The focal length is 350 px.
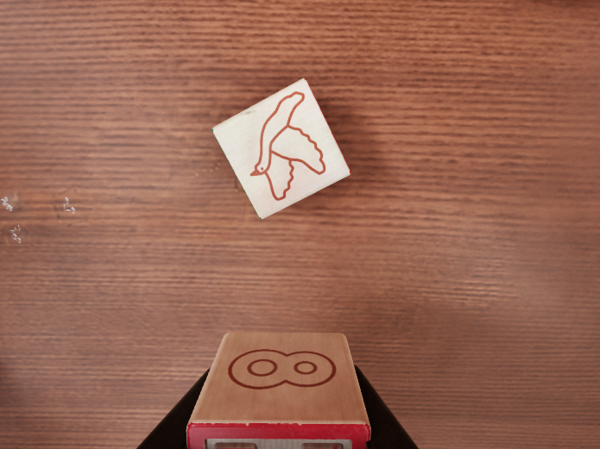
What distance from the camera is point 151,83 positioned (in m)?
0.12

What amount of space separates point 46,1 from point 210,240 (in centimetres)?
9.9

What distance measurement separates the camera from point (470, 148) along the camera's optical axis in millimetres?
127

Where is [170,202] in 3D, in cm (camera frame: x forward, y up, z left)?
(13.2, 0.9, 4.9)

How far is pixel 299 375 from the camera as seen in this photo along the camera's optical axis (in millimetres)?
68

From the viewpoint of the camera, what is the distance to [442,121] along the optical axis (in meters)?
0.12

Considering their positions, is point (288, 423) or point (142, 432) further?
point (142, 432)

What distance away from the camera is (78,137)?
12.7 cm

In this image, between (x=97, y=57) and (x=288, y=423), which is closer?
(x=288, y=423)

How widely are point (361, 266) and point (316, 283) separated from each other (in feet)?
0.06

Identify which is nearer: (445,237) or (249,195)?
(249,195)

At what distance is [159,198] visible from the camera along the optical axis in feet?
0.43

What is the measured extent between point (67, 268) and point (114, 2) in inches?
3.91

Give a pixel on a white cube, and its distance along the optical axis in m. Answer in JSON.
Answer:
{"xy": [307, 155], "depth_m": 0.098}

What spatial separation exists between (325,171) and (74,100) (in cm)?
9.6

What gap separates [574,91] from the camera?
0.12 metres

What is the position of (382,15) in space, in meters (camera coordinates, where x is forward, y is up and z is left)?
(0.118, 0.071, -0.028)

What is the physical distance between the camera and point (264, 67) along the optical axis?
0.12 meters
